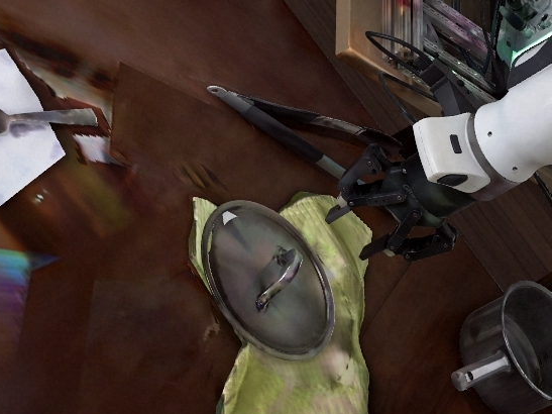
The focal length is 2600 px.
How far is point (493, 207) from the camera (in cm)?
467.5
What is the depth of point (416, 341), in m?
3.025
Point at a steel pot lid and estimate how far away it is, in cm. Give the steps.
Position in the image: (272, 269)
Opposite edges: (222, 204), (313, 357)
Size in pixels = sqrt((313 - 222)^2 + (357 - 204)^2) = 178 px
True size: about 19.5 cm
Depth = focal length * true size / size in pixels = 2600 * 19.5 / 178 = 284.8 cm
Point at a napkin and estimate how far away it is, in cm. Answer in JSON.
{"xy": [14, 161], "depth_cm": 266.1}
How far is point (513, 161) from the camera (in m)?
2.616
